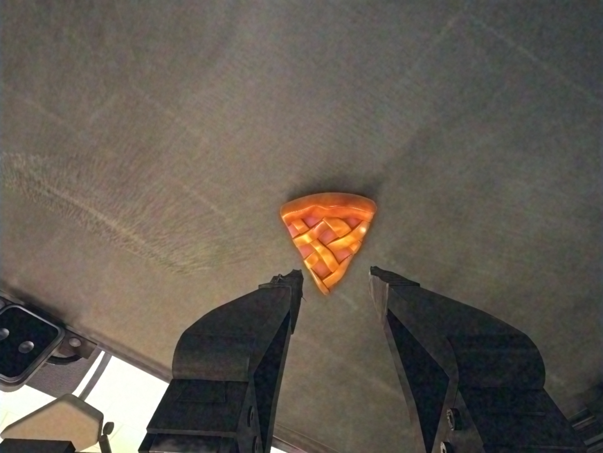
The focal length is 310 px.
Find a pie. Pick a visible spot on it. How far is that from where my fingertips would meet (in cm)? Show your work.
Where the fingertips would meet: at (336, 273), depth ≈ 15.0 cm
Pie: at (324, 216), depth ≈ 18.0 cm
Ahead = object depth − fingertip depth = 18.0 − 15.0 = 3.0 cm
Right of the fingertips ≈ -0.4 cm
Down from the fingertips ≈ -2.9 cm
Distance = √(ahead² + right² + down²) = √(3.0² + (-0.4)² + (-2.9)²) = 4.2 cm
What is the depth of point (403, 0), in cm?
14.6
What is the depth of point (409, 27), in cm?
15.1
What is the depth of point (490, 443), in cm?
5.9
